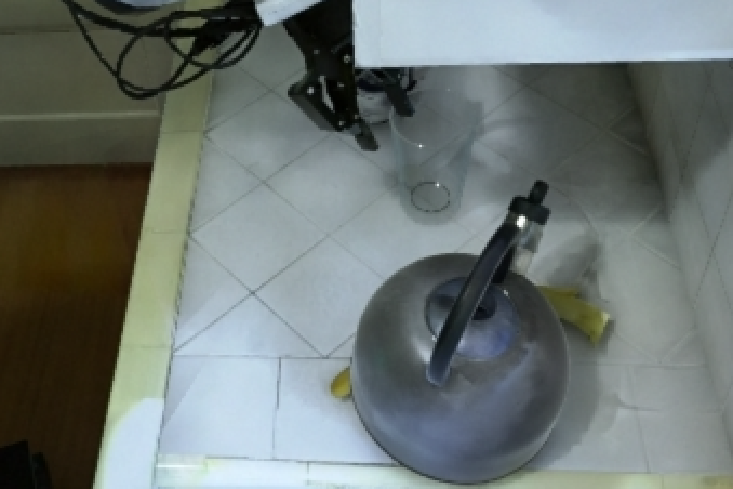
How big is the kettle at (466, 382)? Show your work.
True span ~ 19.7 cm
Endpoints: (413, 261), (507, 475)
Span in the image = sqrt((507 - 413)**2 + (475 - 261)**2) = 234 px
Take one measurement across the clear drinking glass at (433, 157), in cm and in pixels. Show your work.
True span ~ 15.0 cm
Endpoints: (433, 86), (433, 224)
Span in the image = 224 - 86 = 138 px
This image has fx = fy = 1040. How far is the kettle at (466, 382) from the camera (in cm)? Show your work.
Depth = focal length * true span / span in the image = 1040 * 19.7 / 234 = 87.6 cm
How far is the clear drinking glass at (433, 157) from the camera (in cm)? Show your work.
Depth = focal length * true span / span in the image = 1040 * 15.0 / 138 = 113.0 cm
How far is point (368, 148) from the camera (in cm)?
100.9
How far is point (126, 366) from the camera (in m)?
1.040
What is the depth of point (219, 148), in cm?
124.7
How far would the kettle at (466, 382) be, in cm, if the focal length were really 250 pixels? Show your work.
Depth = focal length * true span / span in the image = 250 * 19.7 / 234 = 21.0 cm
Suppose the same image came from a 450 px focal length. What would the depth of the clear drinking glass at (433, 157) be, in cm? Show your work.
Depth = focal length * true span / span in the image = 450 * 15.0 / 138 = 48.9 cm
